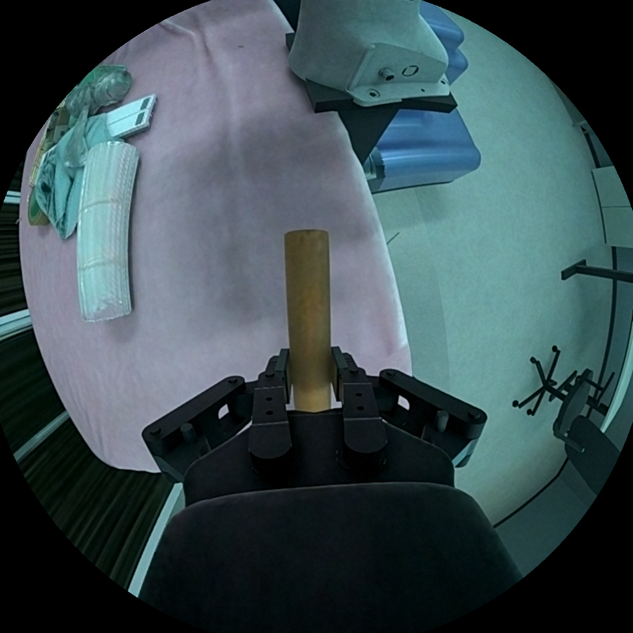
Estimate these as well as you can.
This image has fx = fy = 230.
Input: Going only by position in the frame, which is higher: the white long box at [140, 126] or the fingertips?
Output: The white long box at [140, 126]
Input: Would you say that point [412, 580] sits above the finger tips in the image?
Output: No
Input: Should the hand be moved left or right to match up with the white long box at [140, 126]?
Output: Left
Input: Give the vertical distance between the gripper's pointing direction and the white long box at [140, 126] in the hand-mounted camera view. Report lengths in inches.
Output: Up: 11.0 inches
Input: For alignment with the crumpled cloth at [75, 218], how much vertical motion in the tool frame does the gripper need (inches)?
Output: Up: 6.7 inches
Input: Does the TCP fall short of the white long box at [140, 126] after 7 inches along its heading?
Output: No
